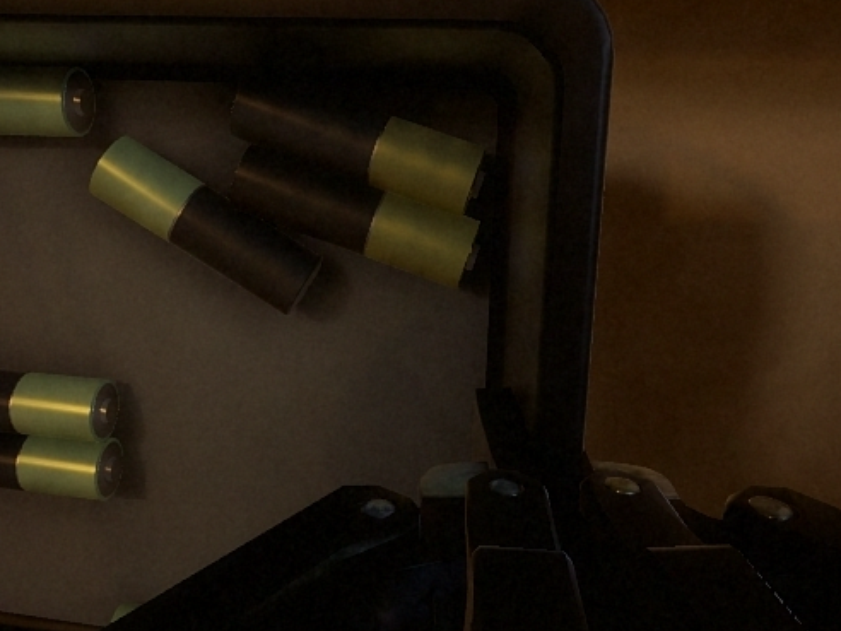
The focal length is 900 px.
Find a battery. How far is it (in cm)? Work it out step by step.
Position in the image: (405, 171)
Edges: (234, 100), (482, 185)
Size in the image = √((482 − 234)² + (185 − 100)²) = 262 px
True size ≈ 4.9 cm
Distance = focal length × true size ÷ size in the image = 900 × 4.9 ÷ 262 = 16.8 cm
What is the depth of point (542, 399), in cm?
13.9
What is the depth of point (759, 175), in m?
0.23
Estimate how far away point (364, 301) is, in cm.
19.0
